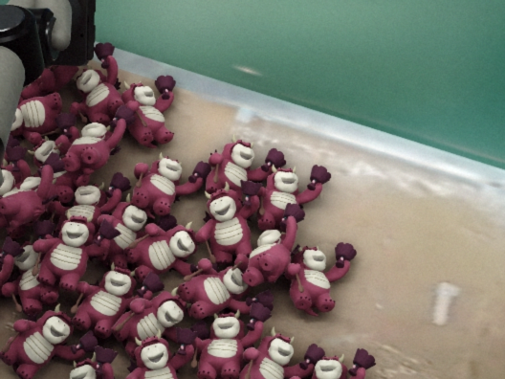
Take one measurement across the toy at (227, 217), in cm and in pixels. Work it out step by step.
Physical size: about 7.8 cm
Endpoints: (220, 265), (232, 189)
Size in pixels = sqrt((232 - 220)^2 + (265 - 189)^2) = 77 px
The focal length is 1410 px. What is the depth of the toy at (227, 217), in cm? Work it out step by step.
Depth = focal length * physical size / size in pixels = 1410 * 7.8 / 77 = 142.8 cm
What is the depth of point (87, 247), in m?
1.40
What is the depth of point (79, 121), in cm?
153.4
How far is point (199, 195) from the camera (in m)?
1.49
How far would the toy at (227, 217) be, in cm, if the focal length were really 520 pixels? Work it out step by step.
Depth = focal length * physical size / size in pixels = 520 * 7.8 / 77 = 52.7 cm
